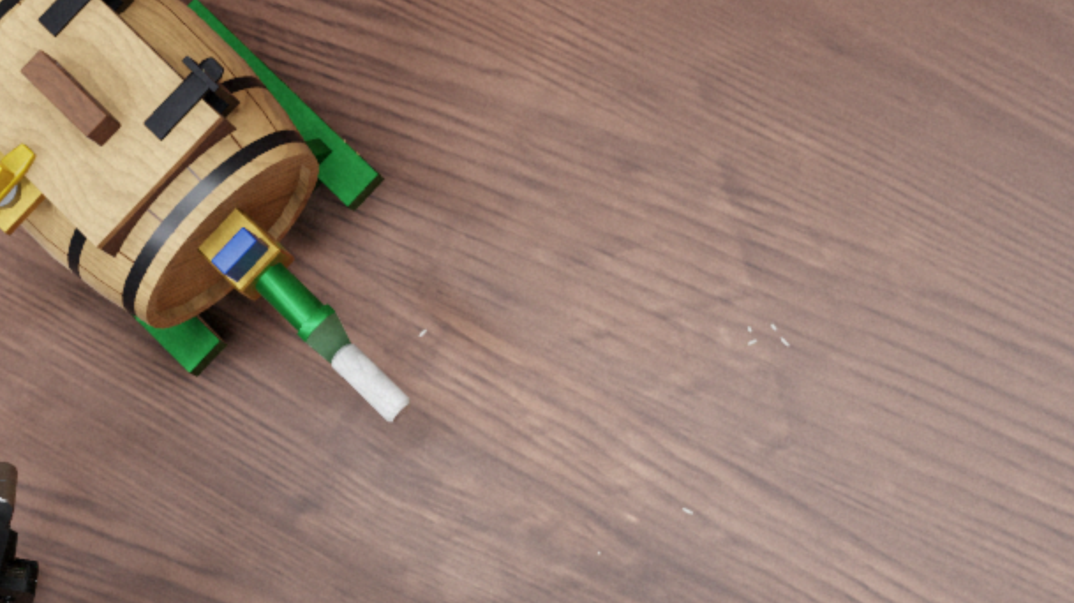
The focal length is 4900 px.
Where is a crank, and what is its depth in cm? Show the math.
Location: (390, 401)
Opposite edges: (264, 271), (405, 412)
Size in pixels = √((405 - 264)² + (412 - 271)²) = 199 px
Real size ≈ 9.7 cm
Distance = focal length · real size / size in pixels = 4900 · 9.7 / 199 = 238.8 cm
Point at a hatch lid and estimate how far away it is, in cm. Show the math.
Location: (92, 66)
Opposite edges: (3, 22), (165, 179)
Size in pixels = √((165 - 3)² + (179 - 22)²) = 226 px
Real size ≈ 10.9 cm
Distance = focal length · real size / size in pixels = 4900 · 10.9 / 226 = 236.3 cm
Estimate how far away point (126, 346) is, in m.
2.417
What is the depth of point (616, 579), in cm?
233.9
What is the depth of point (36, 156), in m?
2.242
